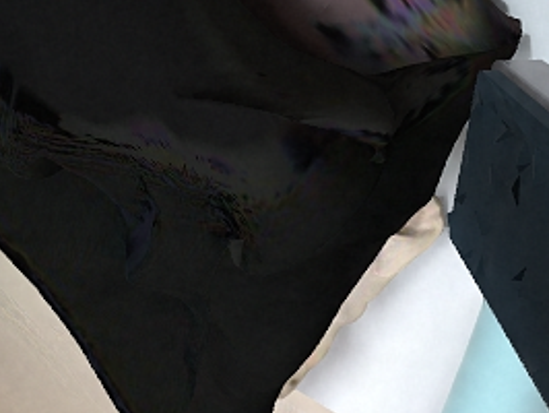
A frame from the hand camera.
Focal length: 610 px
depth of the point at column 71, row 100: 243 mm
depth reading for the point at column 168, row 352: 297 mm
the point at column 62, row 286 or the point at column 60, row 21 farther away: The point at column 62, row 286
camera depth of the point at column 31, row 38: 245 mm
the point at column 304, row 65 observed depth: 236 mm
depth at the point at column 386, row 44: 247 mm
